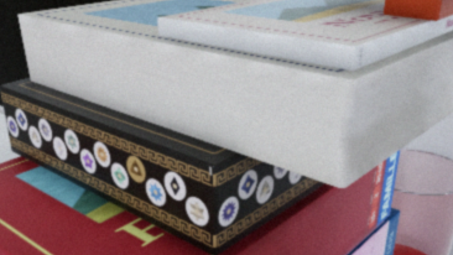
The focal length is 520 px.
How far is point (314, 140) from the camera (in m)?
0.21
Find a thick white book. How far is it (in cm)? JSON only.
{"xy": [130, 79], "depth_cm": 28.1}
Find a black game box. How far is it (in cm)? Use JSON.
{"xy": [212, 204], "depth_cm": 24.1}
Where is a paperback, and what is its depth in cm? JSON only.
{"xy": [348, 35], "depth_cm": 21.4}
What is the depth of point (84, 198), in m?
0.31
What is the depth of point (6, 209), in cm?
30.3
